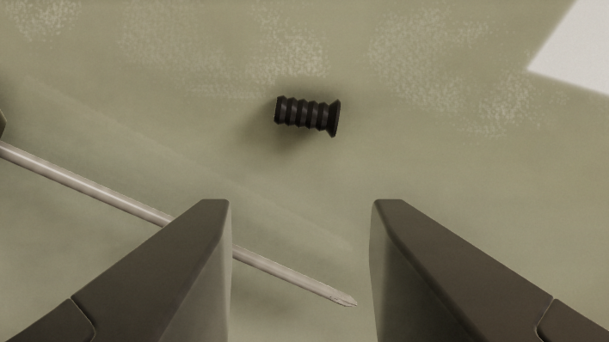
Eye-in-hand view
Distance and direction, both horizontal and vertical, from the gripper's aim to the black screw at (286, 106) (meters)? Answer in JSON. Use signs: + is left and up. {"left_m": 0.002, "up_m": 0.014}
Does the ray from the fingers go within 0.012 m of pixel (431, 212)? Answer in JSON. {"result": false}
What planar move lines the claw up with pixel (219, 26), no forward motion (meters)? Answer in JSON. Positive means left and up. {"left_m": 0.012, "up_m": 0.026}
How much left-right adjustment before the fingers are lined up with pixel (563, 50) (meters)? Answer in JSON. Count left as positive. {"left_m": -0.040}
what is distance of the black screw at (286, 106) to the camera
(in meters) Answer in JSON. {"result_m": 0.109}
